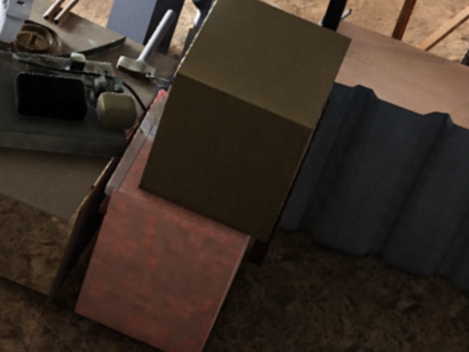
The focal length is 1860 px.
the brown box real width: 0.32 metres
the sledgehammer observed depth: 4.72 metres
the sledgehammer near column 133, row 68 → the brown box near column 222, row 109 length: 0.69 metres
